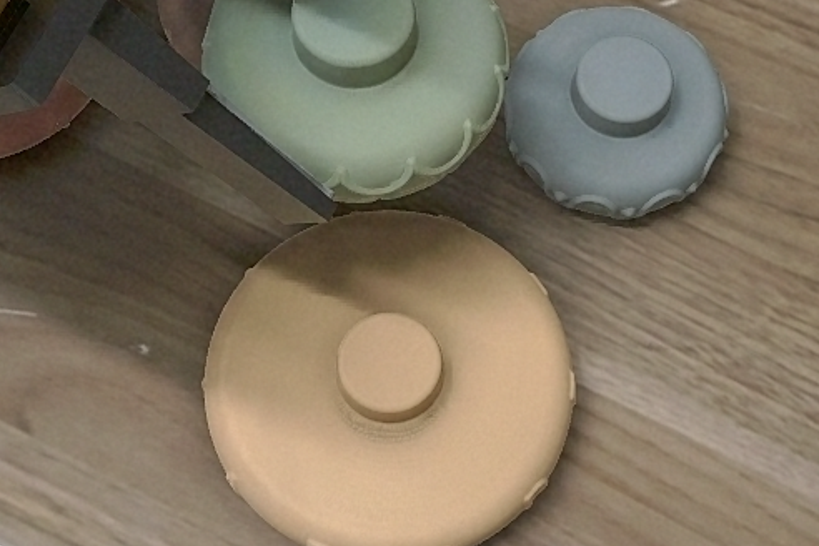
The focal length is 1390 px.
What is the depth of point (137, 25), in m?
0.252
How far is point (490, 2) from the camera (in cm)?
30.5
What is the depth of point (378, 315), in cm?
34.1
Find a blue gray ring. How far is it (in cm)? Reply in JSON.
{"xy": [636, 102], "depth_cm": 36.0}
